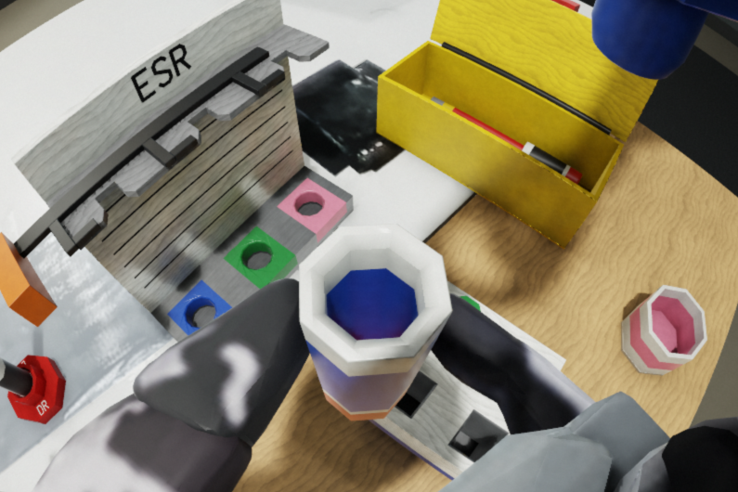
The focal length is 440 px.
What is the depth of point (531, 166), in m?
0.322
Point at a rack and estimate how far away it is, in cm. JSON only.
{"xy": [205, 201], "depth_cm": 29.5}
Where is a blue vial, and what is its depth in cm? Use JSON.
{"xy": [394, 289], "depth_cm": 7.1}
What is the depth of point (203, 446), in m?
0.049
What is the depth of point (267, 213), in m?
0.353
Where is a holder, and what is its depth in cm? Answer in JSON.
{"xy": [45, 390], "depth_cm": 26.7}
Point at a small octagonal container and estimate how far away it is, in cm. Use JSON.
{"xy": [660, 319], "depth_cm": 30.4}
